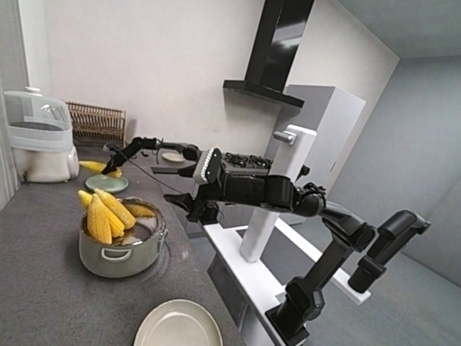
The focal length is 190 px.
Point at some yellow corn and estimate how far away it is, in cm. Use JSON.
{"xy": [100, 220], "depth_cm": 53.3}
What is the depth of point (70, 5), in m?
1.266
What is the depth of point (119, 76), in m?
1.554
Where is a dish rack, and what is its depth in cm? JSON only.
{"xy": [88, 137], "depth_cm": 150.7}
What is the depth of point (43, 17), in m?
1.190
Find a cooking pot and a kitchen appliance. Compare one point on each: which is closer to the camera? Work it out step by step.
Cooking pot: pixel (145, 247), depth ≈ 54.1 cm
Kitchen appliance: pixel (48, 131), depth ≈ 80.4 cm
Depths: 54.1 < 80.4
Closer: cooking pot
